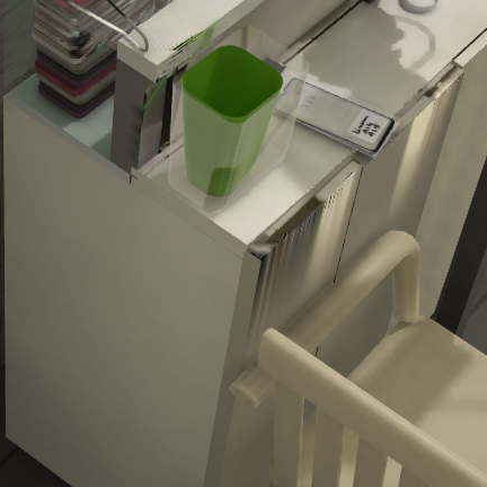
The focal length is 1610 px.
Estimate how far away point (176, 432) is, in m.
2.476
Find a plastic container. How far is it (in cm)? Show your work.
Pixel: (200, 139)
Endpoints: (205, 210), (253, 27)
Span in the image = √((253 - 205)² + (210 - 27)²) = 189 px
Actual span ≈ 24.5 cm
Distance from the camera = focal length · actual span / span in the image = 1610 · 24.5 / 189 = 208.7 cm
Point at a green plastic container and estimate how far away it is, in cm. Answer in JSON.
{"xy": [239, 87], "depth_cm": 208.0}
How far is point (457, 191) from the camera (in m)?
2.773
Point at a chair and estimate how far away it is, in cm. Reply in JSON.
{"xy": [409, 388], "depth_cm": 255.2}
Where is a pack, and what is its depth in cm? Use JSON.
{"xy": [328, 104], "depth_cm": 225.2}
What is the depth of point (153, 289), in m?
2.264
